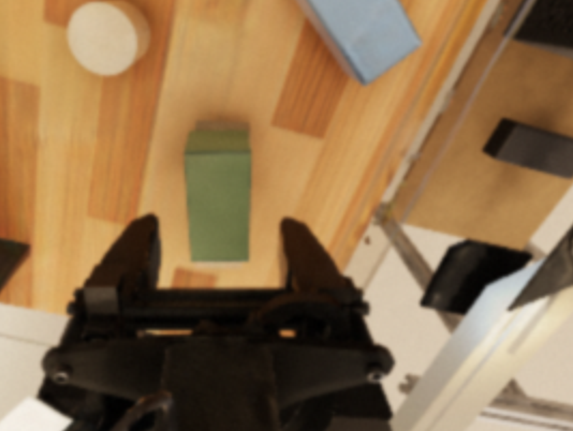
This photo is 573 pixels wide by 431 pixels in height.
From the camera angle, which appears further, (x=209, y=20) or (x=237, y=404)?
(x=209, y=20)

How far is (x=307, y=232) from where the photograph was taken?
15.8cm

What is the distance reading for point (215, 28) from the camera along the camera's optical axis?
168mm

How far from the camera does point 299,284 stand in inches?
5.14

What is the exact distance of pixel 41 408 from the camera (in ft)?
1.21

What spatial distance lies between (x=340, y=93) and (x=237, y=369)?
0.15 m

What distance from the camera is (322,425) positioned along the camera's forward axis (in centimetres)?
39.5

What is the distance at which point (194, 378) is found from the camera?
3.75 inches

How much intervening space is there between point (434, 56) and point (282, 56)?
2.96 inches

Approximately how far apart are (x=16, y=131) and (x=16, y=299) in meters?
0.13

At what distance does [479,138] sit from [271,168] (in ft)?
1.77

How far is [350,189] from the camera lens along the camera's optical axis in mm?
228

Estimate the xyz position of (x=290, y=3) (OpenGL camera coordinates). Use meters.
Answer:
(0.001, 0.100, -0.168)

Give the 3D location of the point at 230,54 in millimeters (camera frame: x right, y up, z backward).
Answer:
(-29, 80, -175)

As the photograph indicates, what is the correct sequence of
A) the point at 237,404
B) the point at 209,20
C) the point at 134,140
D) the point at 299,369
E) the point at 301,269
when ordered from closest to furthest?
the point at 237,404, the point at 299,369, the point at 301,269, the point at 209,20, the point at 134,140

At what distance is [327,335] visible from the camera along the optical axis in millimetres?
123

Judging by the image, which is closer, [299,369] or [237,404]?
[237,404]
